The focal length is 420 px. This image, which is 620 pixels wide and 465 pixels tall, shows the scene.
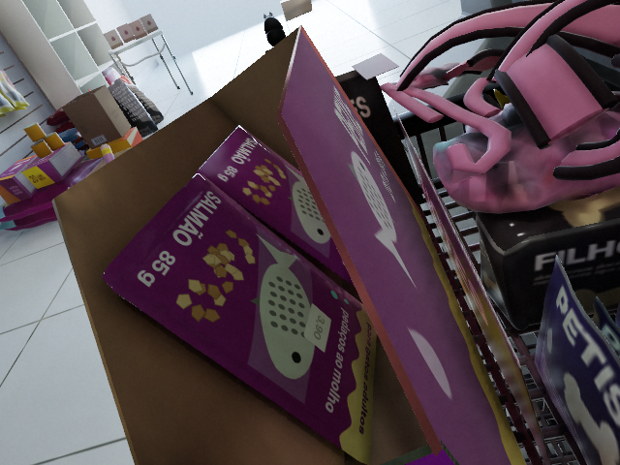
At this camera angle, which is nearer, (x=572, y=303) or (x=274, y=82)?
(x=572, y=303)

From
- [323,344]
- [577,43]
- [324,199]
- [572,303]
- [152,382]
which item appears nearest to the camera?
[324,199]

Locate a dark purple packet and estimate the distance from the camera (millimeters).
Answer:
(581, 378), 160 millimeters

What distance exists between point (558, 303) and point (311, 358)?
0.109m

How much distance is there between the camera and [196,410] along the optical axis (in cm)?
15.1

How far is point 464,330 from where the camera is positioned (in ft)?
0.680

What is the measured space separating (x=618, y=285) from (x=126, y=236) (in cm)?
24.2

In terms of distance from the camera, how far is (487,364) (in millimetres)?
238

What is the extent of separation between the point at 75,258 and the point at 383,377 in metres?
0.158

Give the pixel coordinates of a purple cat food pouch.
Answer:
(221, 255)

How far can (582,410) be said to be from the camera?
16.2 centimetres

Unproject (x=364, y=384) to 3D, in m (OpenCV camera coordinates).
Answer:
(0.028, 0.077, 0.215)

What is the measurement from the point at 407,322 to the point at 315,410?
8.8 centimetres

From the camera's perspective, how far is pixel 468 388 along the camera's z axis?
140 mm

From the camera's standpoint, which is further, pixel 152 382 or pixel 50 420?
pixel 50 420

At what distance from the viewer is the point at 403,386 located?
82mm

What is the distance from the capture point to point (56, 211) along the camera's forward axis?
0.553 ft

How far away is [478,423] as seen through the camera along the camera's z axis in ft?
0.412

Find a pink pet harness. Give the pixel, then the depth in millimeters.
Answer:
(540,71), 191 millimeters

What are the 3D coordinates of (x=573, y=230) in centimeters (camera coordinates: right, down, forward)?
(12.6, -0.1, 20.4)
